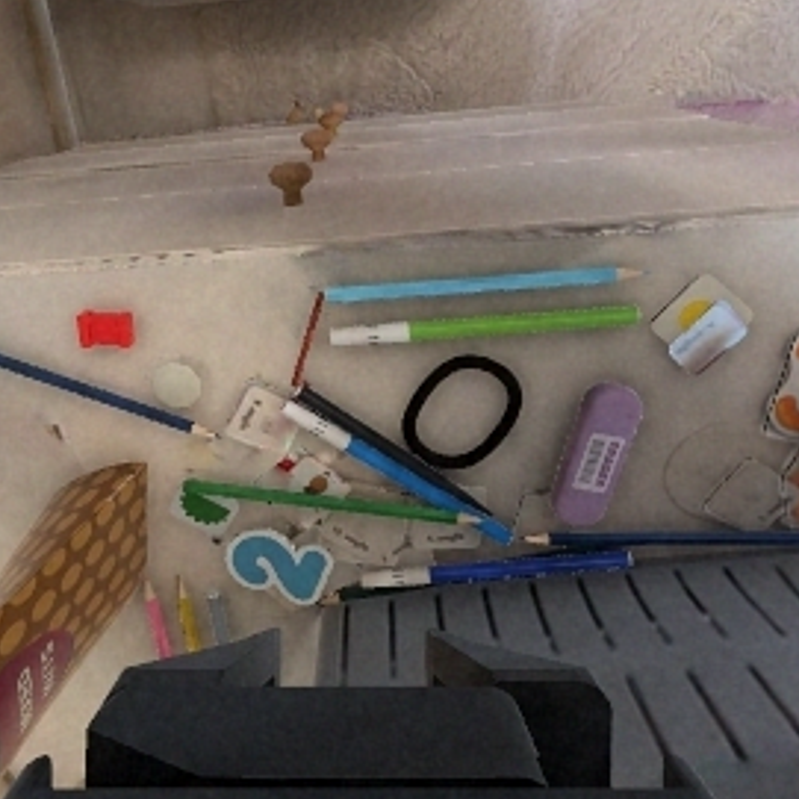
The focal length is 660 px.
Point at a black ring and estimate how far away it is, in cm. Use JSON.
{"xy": [496, 434], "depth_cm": 35.8}
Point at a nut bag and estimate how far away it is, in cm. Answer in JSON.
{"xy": [10, 641], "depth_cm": 27.3}
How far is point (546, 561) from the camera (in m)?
0.381
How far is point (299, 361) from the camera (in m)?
0.348
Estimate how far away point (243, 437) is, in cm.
36.7
